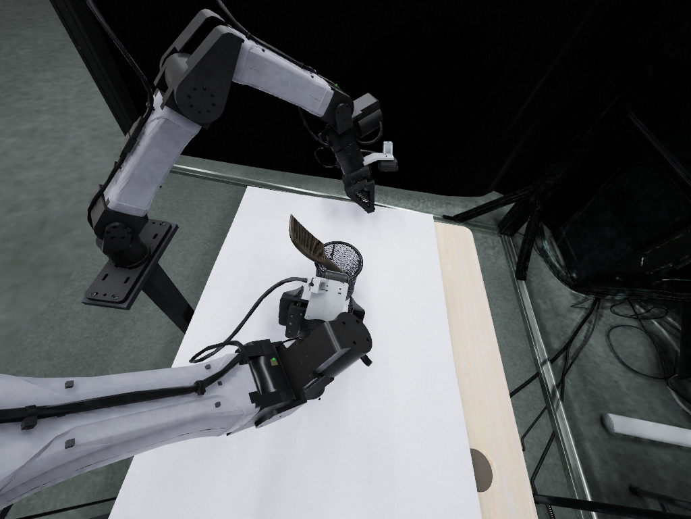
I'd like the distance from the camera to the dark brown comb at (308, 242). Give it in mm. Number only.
461
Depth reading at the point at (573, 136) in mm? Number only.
1189
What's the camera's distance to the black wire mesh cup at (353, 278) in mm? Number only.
489
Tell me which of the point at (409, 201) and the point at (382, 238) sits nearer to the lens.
point at (382, 238)
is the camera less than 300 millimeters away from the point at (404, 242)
no
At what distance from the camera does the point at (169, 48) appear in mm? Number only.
389
